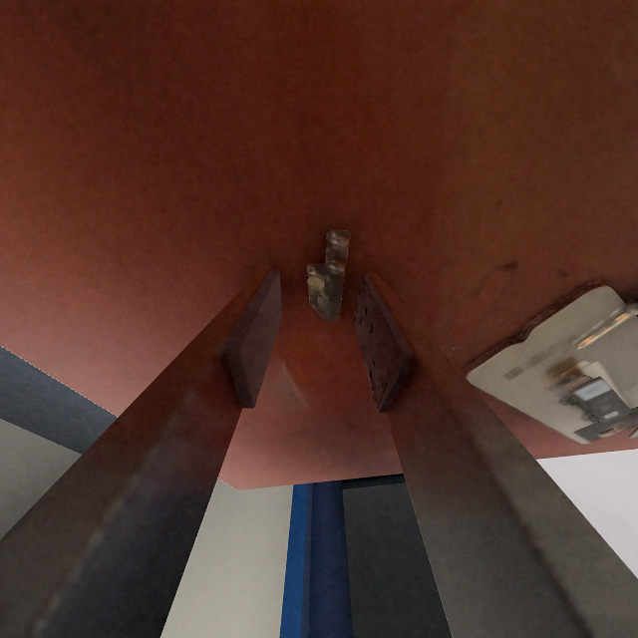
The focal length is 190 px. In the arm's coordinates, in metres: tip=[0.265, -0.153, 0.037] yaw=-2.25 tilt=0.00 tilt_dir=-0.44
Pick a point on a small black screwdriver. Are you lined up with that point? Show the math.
Small black screwdriver: at (632, 307)
Going straight down, the gripper lands at: (318, 288)
Error right in the image ≈ 0.142 m
Error up in the image ≈ 0.000 m
Image right, in the arm's axes = (cos(yaw), sin(yaw)) = (cos(-2.25), sin(-2.25)) = (-0.628, -0.778)
Image up, in the arm's axes = (-sin(yaw), cos(yaw)) = (0.778, -0.628)
Move = error right * image right + error up * image up = 0.142 * (-0.628, -0.778) + 0.000 * (0.778, -0.628) = (-0.089, -0.110) m
New position = tip + move = (0.265, -0.153) + (-0.089, -0.110) = (0.176, -0.263) m
Distance to move = sqrt((-0.089)^2 + (-0.110)^2) = 0.141 m
Lined up (within 0.02 m)? 0.141 >= 0.02, so no
